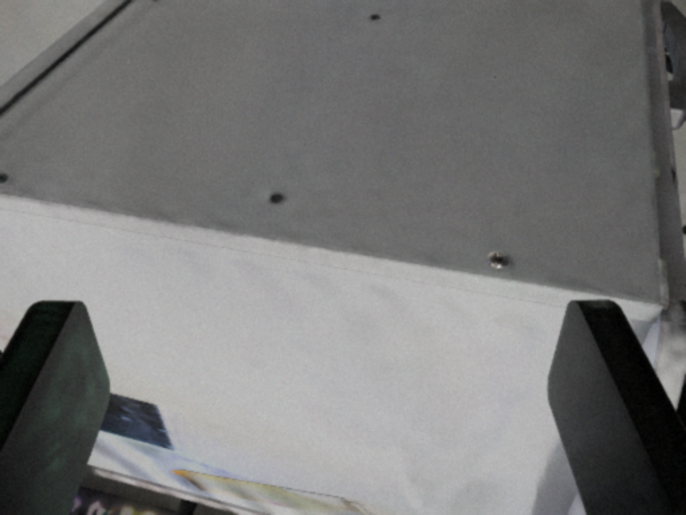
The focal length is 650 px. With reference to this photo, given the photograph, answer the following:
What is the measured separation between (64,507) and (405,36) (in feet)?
0.93

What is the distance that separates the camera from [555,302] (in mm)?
208

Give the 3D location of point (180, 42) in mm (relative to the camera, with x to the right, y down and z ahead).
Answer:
(-83, -109, 332)

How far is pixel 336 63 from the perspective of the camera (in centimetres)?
30.9

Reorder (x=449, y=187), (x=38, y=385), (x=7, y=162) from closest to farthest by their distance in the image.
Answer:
(x=38, y=385) < (x=449, y=187) < (x=7, y=162)

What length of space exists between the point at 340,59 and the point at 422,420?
0.559 ft

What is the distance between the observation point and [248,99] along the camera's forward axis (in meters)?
0.29

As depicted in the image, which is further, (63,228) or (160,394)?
(160,394)

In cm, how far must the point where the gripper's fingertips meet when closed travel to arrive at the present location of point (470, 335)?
13.5

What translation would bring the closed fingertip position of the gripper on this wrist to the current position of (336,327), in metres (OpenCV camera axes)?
(0.001, 0.019, 0.144)

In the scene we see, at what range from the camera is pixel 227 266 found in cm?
24.7

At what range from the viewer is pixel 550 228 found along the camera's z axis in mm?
222

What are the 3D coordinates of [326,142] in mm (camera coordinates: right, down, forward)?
(-7, -46, 264)

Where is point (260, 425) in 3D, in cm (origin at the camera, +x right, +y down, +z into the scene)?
(-4.2, 8.5, 33.0)

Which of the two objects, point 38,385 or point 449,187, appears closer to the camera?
point 38,385

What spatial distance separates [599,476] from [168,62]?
11.31 inches

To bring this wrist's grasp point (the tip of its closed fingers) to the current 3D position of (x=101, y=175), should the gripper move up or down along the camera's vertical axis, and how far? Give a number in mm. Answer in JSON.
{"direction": "up", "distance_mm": 41}

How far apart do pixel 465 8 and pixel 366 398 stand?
0.680 ft

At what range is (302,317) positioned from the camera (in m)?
0.26

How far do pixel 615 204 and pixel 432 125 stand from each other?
0.261 feet

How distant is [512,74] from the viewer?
29.4cm

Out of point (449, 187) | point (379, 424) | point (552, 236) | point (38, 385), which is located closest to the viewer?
point (38, 385)

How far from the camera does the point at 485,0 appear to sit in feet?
1.14

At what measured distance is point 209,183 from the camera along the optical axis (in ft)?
0.82

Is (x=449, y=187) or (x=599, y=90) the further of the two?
(x=599, y=90)

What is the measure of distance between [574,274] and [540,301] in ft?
0.04

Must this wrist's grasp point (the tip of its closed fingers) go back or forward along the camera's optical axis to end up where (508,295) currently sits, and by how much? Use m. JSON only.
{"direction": "forward", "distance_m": 0.101}
